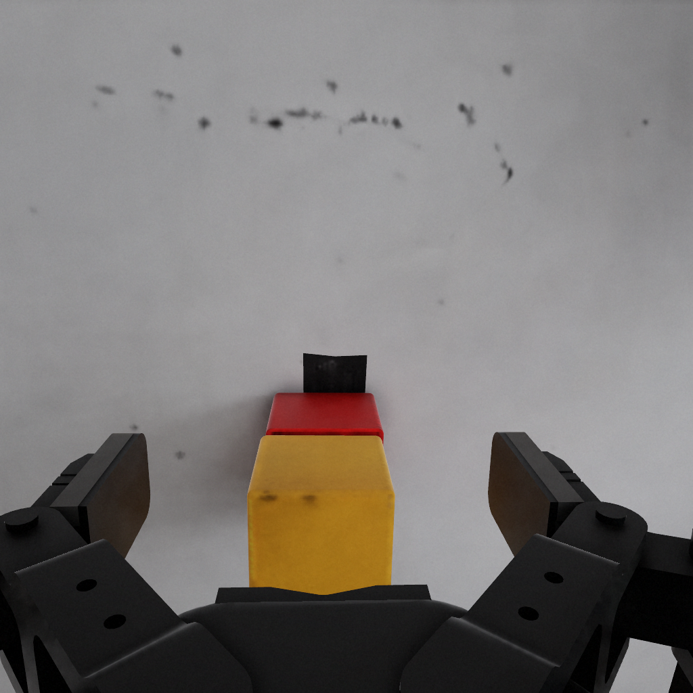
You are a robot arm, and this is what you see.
In order to align with pixel (x=583, y=206), should the arm translate left or right? I'd say right.
In order to align with pixel (x=75, y=101), should the arm translate left or right? I'd say left.
In order to align with pixel (x=674, y=69), should the arm translate left or right? I'd say right.
In this picture, how far from the camera is pixel (x=75, y=101)? Somewhere near 0.241 m.
